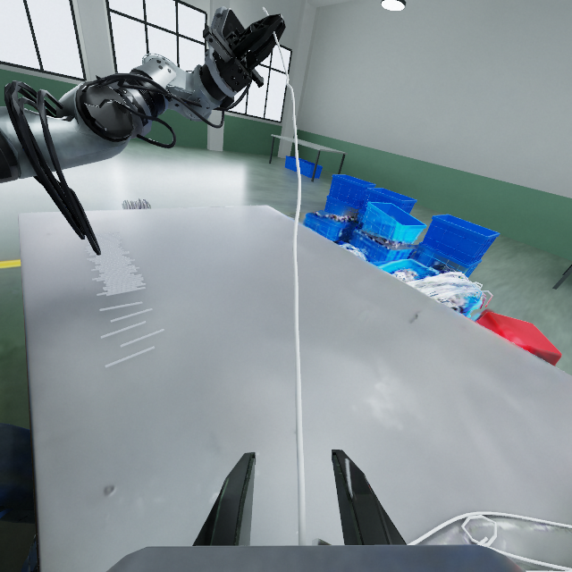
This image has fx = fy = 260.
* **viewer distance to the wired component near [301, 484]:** 11cm
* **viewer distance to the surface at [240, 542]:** 8cm
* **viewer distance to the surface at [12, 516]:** 40cm
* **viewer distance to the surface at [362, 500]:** 8cm
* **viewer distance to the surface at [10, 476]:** 36cm
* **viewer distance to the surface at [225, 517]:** 8cm
